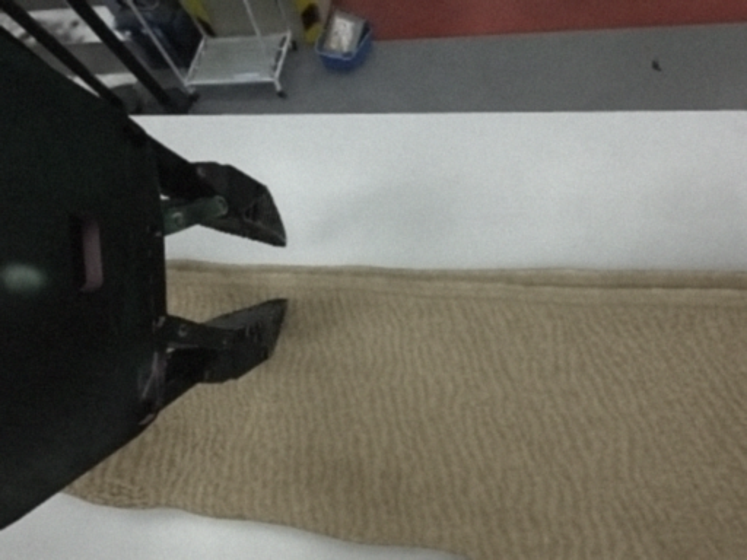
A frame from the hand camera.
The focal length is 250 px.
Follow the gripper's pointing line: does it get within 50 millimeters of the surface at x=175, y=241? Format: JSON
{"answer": false}
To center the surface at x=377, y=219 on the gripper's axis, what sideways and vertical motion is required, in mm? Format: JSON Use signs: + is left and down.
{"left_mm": -73, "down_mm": -45}
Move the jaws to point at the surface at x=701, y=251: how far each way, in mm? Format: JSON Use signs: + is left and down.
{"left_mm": -309, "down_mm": -15}
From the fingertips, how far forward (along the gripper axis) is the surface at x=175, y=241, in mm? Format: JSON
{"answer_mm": 22}
